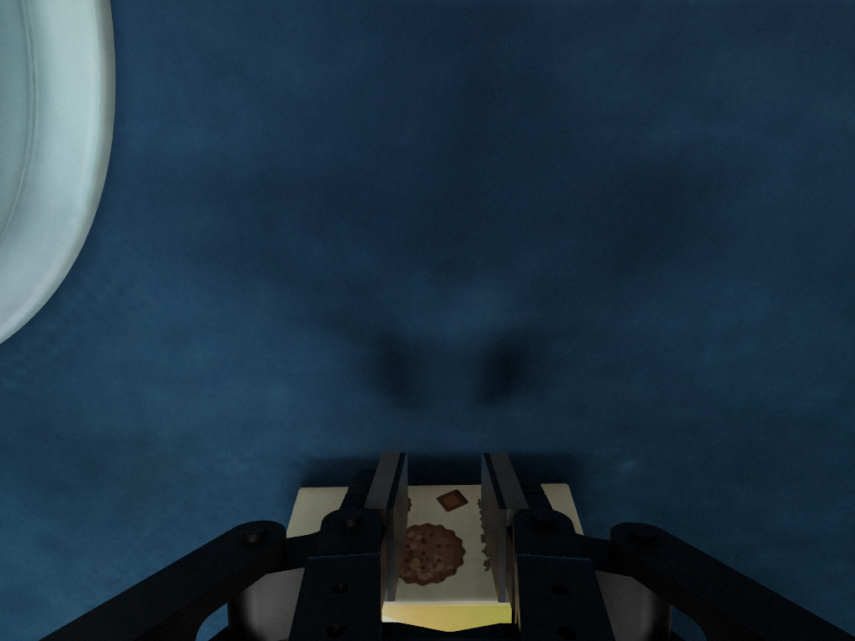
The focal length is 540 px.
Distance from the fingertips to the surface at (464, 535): 4 cm.
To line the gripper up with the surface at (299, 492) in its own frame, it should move 5 cm left and 2 cm down.
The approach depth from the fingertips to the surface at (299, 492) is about 5 cm.
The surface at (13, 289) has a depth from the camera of 16 cm.
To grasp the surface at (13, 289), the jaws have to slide left.
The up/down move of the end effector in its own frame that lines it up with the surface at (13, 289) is 6 cm up.
